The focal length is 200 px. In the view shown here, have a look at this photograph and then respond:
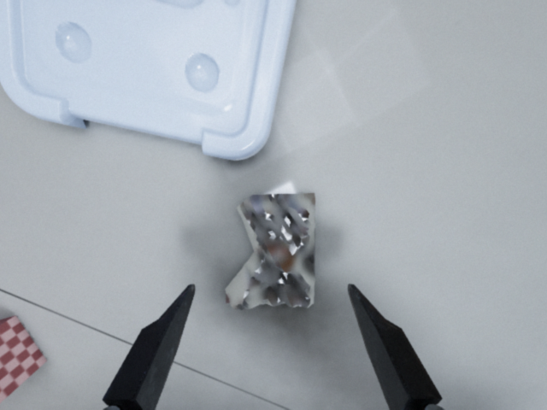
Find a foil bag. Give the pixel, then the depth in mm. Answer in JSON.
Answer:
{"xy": [282, 274], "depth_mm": 190}

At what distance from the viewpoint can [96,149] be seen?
0.544 ft

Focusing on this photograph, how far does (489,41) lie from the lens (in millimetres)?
154

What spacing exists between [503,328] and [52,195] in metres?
0.461

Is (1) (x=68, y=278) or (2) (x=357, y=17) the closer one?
(2) (x=357, y=17)

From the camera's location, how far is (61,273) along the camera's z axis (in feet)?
0.628

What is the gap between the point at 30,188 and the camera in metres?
0.172

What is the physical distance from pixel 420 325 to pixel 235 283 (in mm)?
198

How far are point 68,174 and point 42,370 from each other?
9.05 inches

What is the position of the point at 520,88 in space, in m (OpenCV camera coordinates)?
(0.195, -0.092, 0.162)

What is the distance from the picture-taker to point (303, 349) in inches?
8.52

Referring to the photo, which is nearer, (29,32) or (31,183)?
(29,32)

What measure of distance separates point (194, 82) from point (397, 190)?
185 mm

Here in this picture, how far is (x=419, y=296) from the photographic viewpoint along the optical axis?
204 mm

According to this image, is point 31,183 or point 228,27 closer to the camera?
point 228,27

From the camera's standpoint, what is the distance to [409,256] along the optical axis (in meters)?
0.193

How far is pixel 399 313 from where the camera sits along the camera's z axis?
0.681ft

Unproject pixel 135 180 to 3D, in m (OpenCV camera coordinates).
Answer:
(-0.121, -0.021, 0.172)
